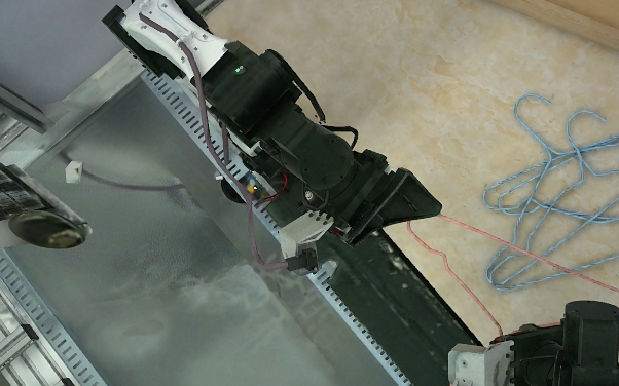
Estimate depth: the surface at <427, 136>.
Answer: 4.8 ft from the camera.
What's the z-distance of the surface at <520, 14> from the camera?
Answer: The depth is 4.8 ft.
How far does the surface at <503, 225> lie from the point of view of this shot?
Answer: About 4.6 ft.
Give an estimate of the distance between the surface at <65, 59> and the surface at <520, 14>.
Answer: It's about 2.4 ft.
How far is the surface at <65, 59> from me, looking through this camera?
Answer: Roughly 4.7 ft.
The surface at <17, 148> closer than 10 ft to the lens? Answer yes or no.
Answer: Yes.
